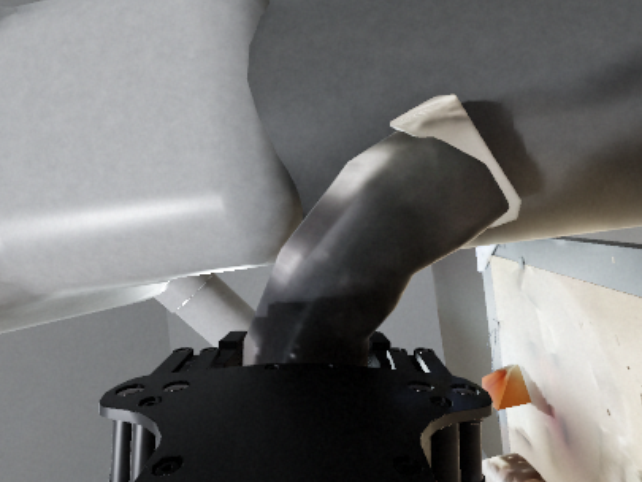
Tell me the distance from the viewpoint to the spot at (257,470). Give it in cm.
about 4.6 centimetres
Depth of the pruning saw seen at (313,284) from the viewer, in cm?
about 10.3 centimetres
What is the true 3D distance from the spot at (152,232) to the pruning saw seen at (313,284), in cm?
about 7.5 centimetres
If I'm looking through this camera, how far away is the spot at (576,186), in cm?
about 13.9 centimetres
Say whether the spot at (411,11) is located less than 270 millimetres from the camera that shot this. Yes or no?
yes
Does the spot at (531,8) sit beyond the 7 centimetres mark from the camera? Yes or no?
yes
